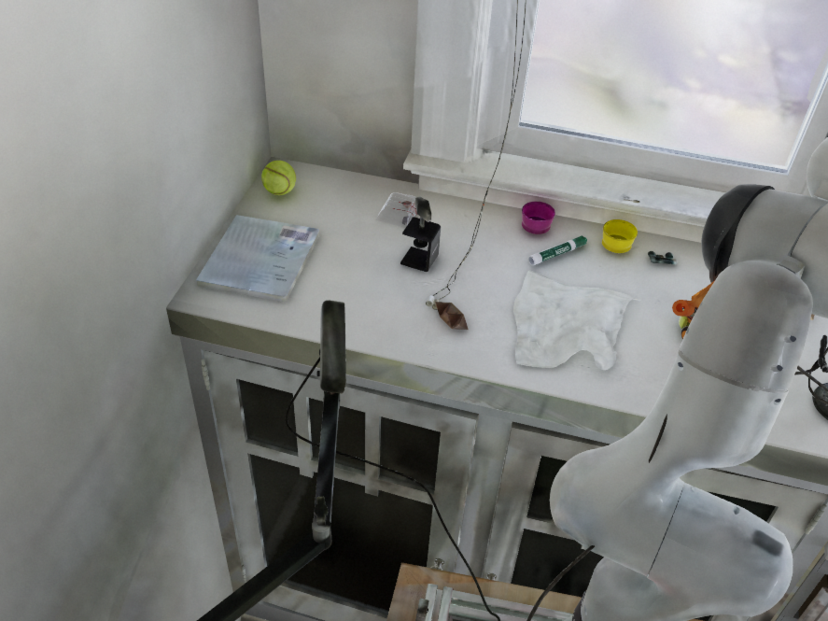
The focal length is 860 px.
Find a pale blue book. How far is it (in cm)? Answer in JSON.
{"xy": [273, 249], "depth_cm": 147.7}
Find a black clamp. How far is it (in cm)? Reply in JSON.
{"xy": [419, 228], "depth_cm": 143.5}
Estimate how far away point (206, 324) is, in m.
1.389
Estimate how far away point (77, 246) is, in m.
1.101
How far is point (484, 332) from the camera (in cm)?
136.5
